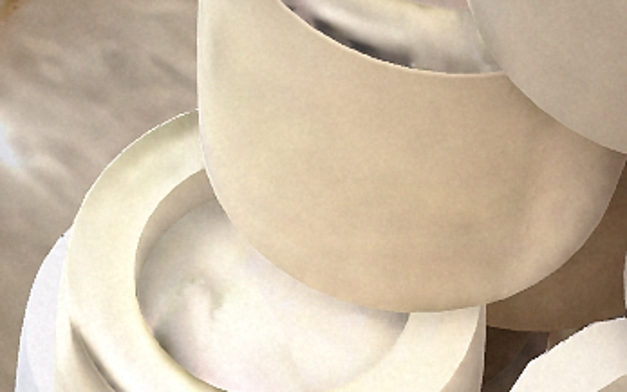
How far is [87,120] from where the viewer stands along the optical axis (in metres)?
1.36

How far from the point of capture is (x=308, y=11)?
35.99 inches

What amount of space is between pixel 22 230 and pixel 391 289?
35.7 centimetres

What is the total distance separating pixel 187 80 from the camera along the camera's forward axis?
1374 mm

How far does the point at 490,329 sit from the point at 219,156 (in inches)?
10.92

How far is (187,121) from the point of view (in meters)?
1.05

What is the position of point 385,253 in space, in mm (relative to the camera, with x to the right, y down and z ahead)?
(21, 17, 984)

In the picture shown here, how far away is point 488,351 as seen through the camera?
127.8cm

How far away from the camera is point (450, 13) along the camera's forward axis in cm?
91.7

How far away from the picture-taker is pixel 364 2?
0.92m

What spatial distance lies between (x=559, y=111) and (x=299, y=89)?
7.9 cm

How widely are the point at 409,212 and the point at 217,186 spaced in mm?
85

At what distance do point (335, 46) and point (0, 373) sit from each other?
42.4cm

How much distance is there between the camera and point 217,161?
1.01 meters

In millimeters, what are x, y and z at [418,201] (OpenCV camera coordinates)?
(30, 2, 956)

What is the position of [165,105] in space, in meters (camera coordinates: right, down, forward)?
(-0.060, -0.037, 1.367)

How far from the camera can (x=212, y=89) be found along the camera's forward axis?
0.98m
